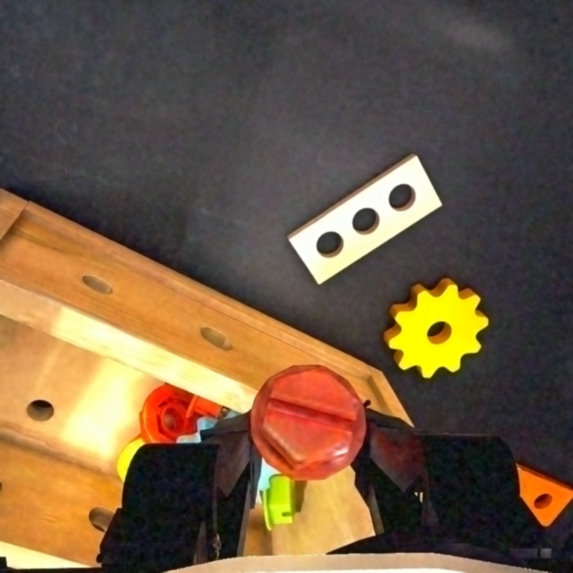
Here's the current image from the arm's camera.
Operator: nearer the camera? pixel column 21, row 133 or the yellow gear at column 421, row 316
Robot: That would be pixel column 21, row 133.
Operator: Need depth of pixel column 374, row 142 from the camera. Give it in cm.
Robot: Somewhere near 27.8 cm.
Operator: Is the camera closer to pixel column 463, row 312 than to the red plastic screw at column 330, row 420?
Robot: No.
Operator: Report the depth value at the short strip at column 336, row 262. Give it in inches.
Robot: Roughly 11.5 in from the viewpoint.
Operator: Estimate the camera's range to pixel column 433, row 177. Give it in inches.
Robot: That's 11.4 in.
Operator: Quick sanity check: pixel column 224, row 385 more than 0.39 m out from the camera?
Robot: No.
